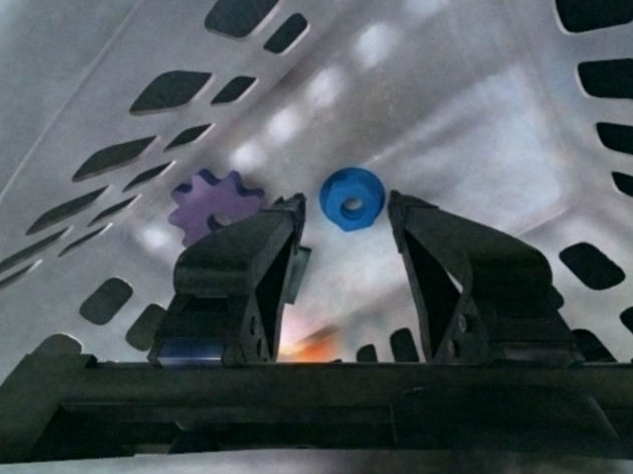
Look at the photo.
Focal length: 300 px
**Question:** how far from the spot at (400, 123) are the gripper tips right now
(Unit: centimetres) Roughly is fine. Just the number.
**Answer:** 4

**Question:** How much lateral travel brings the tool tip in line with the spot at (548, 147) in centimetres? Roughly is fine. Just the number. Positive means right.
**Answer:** 10

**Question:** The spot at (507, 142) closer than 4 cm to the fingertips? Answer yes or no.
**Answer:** no

